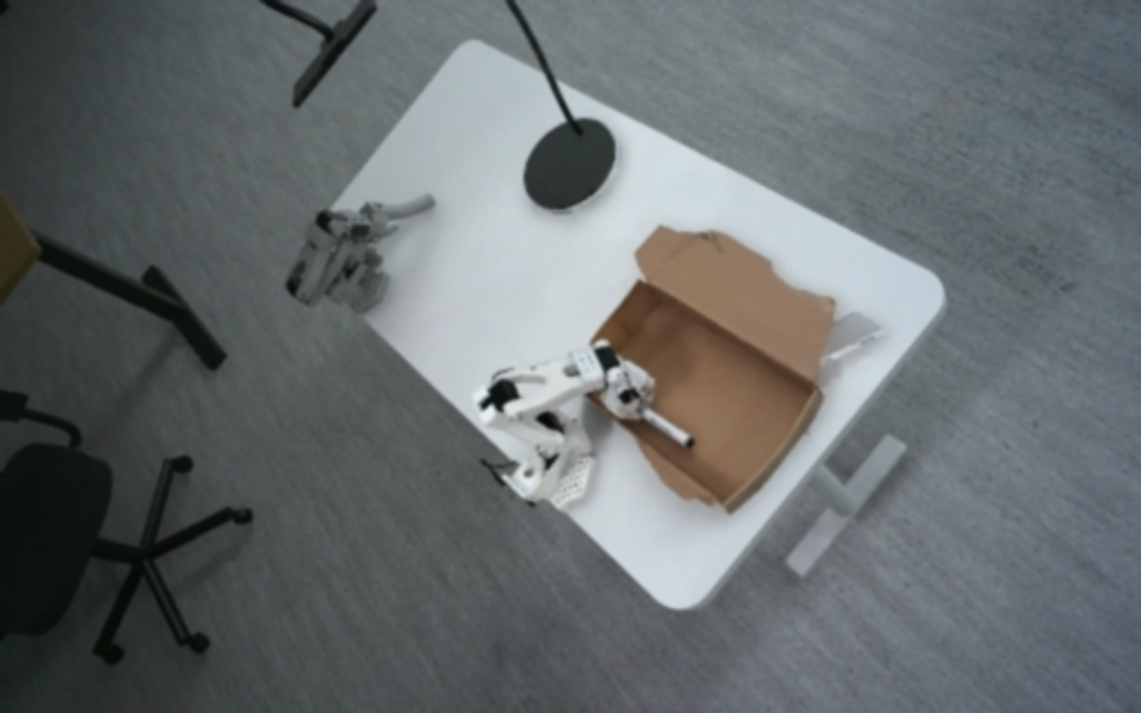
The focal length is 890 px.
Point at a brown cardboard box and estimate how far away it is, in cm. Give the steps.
Position in the image: (694, 304)
Edge pixels: (638, 445), (775, 274)
Span in the image = sqrt((775 - 638)**2 + (445 - 274)**2) = 219 px
Real span ~ 30.5 cm
Distance from the camera = focal length * real span / span in the image = 890 * 30.5 / 219 = 123.9 cm
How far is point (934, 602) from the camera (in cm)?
168.4
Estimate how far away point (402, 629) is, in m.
2.24
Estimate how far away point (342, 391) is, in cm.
264.7
